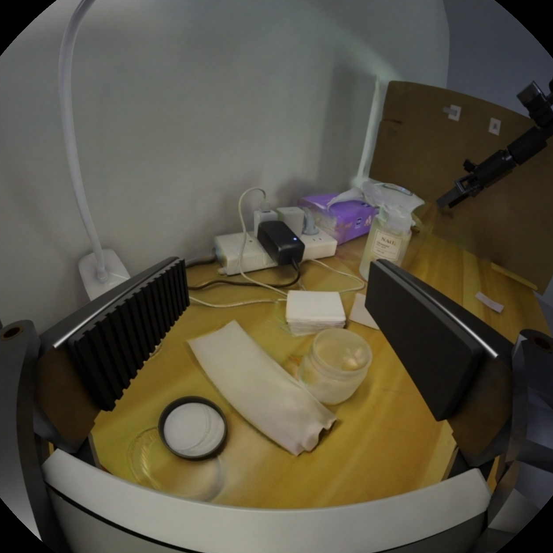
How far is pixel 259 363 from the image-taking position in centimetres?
20.0

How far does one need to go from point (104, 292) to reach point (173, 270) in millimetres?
170

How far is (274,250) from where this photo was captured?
0.961ft

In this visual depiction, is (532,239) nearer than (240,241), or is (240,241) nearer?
(240,241)

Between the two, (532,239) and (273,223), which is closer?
(273,223)

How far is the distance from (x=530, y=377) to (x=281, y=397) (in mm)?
171

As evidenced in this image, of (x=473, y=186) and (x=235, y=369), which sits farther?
(x=473, y=186)

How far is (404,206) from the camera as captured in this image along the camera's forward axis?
1.604 ft

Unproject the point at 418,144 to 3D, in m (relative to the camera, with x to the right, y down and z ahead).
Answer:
(0.391, -0.363, 0.520)

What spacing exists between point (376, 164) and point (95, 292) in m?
0.731

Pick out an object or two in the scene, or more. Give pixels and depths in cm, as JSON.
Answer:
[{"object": "white cloth", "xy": [285, 405], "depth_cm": 16.0}, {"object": "frosted jar", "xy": [321, 366], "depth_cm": 16.5}, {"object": "dark jar lid", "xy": [193, 423], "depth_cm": 15.3}]

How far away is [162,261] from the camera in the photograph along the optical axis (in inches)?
3.36

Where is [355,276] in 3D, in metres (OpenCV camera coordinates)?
(0.117, 0.000, 0.346)

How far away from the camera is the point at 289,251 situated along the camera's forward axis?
288 millimetres

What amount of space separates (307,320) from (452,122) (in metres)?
0.649

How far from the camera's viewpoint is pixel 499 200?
415 millimetres

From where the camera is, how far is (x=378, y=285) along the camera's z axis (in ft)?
0.272

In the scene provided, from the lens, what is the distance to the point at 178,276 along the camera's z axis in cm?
8.8
